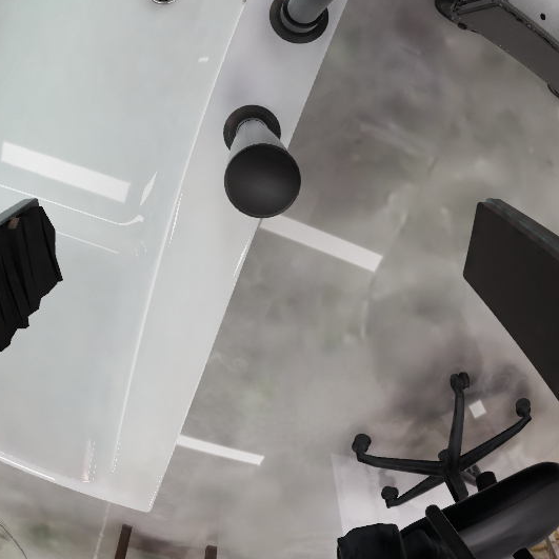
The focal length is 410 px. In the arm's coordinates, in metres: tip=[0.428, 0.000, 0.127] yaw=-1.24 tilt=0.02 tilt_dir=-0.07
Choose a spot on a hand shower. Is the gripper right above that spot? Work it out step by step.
Hand shower: pixel (251, 183)
Going straight down, the gripper lands at: (260, 170)
Error right in the picture ≈ -0.004 m
Error up in the picture ≈ -0.005 m
Picture right, in the arm's axes = (cos(yaw), sin(yaw)) = (cos(-1.24), sin(-1.24)) = (0.325, -0.946)
Picture up, in the arm's axes = (-sin(yaw), cos(yaw)) = (0.946, 0.325)
Move = error right × picture right + error up × picture up = -0.004 × (0.325, -0.946) + (-0.005) × (0.946, 0.325) = (-0.006, 0.002) m
Goal = tip + move = (0.428, 0.000) + (-0.006, 0.002) = (0.422, 0.002) m
Length of the move = √((-0.006)² + 0.002²) = 0.006 m
Lined up (within 0.02 m)? 0.006 < 0.02, so yes
